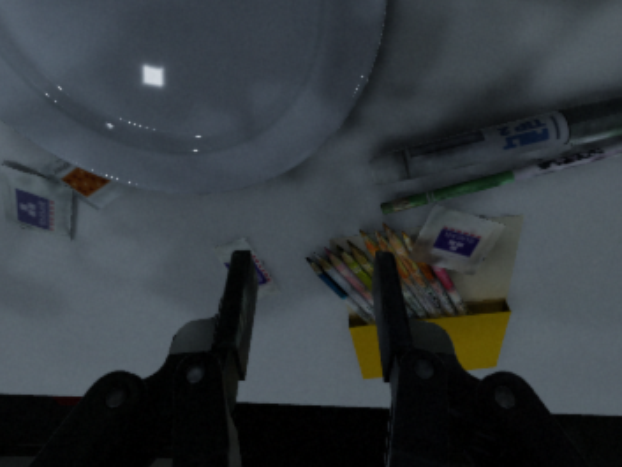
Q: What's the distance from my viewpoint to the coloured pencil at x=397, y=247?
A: 0.227 m.
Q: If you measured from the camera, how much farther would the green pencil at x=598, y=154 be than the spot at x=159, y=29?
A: 0.034 m.
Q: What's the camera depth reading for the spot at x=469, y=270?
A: 0.238 m.
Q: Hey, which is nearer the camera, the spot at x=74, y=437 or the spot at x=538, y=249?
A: The spot at x=74, y=437.
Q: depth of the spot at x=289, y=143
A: 0.172 m.
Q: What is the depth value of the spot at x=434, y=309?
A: 0.278 m.
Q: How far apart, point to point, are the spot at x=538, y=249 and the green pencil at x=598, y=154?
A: 0.081 m.
